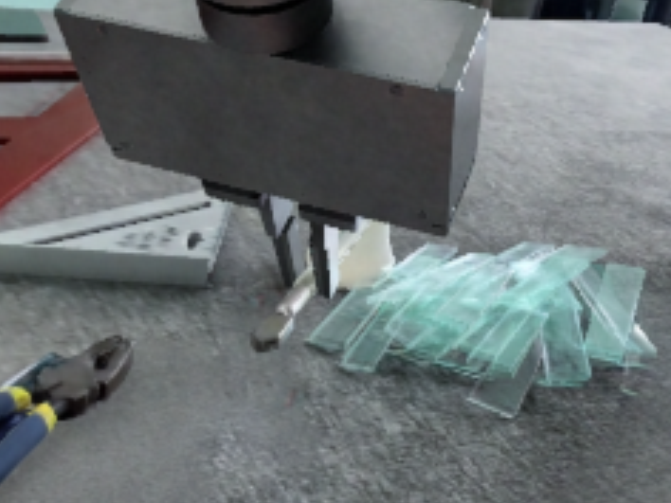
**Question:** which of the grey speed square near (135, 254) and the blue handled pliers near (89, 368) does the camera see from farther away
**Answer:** The grey speed square.

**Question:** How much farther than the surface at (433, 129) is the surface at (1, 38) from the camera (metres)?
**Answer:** 0.79 m.

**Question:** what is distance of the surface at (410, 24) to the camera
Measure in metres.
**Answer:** 0.31 m.

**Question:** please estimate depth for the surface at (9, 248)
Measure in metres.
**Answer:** 0.57 m.

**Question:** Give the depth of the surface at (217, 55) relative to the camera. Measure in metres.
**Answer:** 0.31 m.

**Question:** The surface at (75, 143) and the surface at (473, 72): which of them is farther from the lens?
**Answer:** The surface at (75, 143).

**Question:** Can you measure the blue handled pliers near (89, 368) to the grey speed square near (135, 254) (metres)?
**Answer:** 0.13 m.

